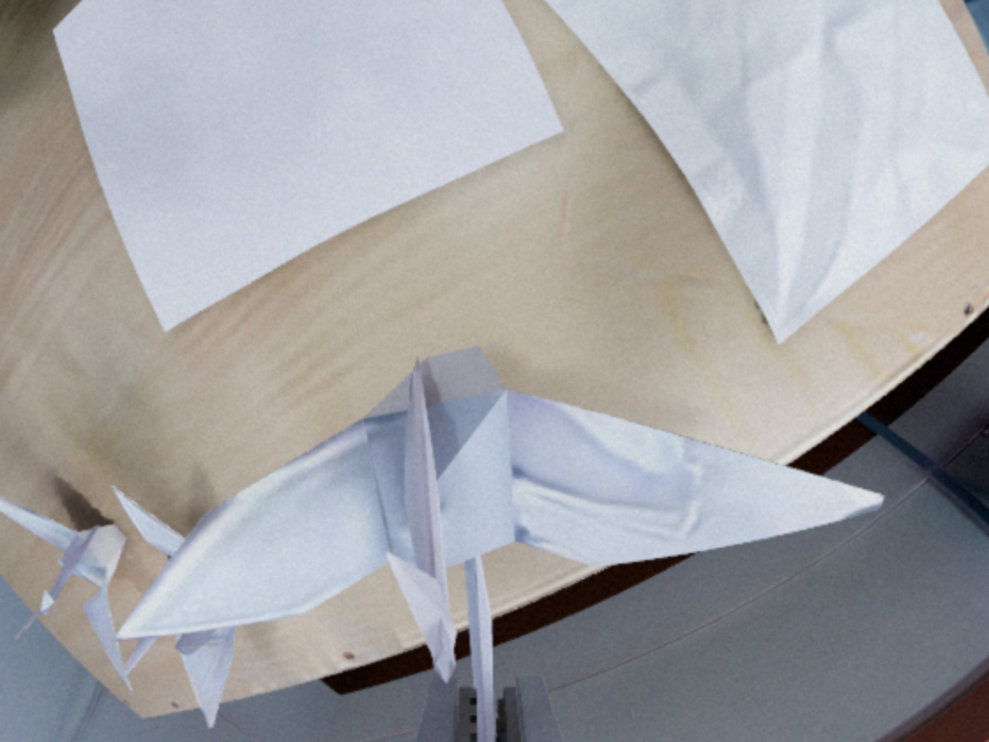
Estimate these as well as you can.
### For alignment with the white paper square at pixel (832, 122), what lateral step should the arm take?
right by 15.8cm

### How far should I advance the hand so its fingertips are level with the white paper square at pixel (832, 122)?
11.0cm

### Need the vertical delta between the gripper's pointing axis and the white paper square at pixel (832, 122) in tool coordinates.
up by 16.3cm

